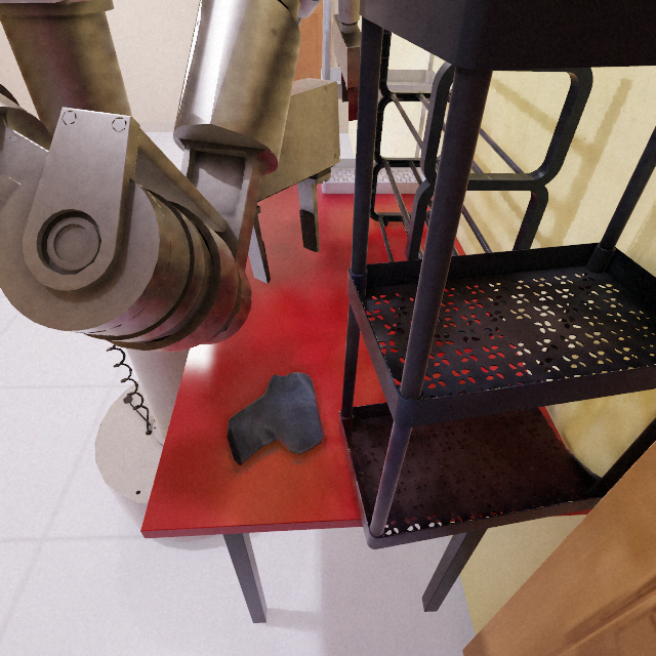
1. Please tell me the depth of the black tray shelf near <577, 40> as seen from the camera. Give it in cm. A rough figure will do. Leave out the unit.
20
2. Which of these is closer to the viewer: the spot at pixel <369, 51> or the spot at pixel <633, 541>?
spot at pixel <369, 51>
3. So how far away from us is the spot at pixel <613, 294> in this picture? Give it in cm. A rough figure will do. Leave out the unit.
53
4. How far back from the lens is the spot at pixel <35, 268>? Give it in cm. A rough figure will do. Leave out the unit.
16
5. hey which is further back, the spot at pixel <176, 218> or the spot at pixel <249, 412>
spot at pixel <249, 412>
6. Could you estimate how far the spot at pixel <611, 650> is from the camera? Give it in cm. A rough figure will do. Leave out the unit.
56
